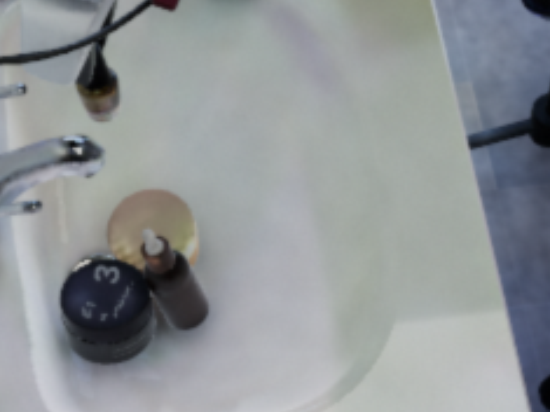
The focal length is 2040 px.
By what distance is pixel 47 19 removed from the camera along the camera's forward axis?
1327mm

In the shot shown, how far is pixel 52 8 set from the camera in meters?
1.324

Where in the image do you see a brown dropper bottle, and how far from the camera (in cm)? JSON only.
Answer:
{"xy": [176, 284], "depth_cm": 158.6}

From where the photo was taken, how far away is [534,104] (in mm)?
2576

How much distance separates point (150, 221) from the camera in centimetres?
164.7

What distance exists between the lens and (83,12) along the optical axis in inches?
52.08

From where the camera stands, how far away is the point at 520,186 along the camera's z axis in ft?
8.581

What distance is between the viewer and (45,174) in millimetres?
1506

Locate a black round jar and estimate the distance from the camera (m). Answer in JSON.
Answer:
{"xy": [122, 354], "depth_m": 1.614}
